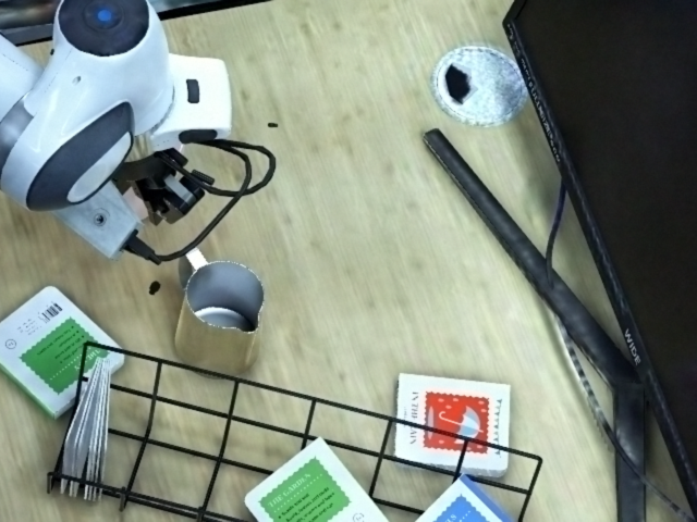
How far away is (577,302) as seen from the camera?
8.962ft

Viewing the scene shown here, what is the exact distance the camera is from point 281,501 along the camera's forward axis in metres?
2.566

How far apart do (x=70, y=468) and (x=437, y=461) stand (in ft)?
1.053

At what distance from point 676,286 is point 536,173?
0.295 metres

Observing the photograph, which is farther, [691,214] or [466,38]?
[466,38]

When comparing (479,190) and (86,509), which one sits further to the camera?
(479,190)

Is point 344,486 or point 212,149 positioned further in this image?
point 212,149

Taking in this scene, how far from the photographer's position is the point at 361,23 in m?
2.889

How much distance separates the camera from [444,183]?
280.1 centimetres

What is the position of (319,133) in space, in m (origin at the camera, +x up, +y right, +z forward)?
(0.120, -0.027, 2.815)

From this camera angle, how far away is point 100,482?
8.361ft

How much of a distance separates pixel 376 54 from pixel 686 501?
541 mm

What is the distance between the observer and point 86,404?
251.3 cm

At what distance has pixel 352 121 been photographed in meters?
2.827

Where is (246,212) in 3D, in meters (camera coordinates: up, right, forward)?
(0.045, -0.094, 2.758)

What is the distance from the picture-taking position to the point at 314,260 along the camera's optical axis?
8.986ft

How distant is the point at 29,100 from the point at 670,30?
1.928 feet
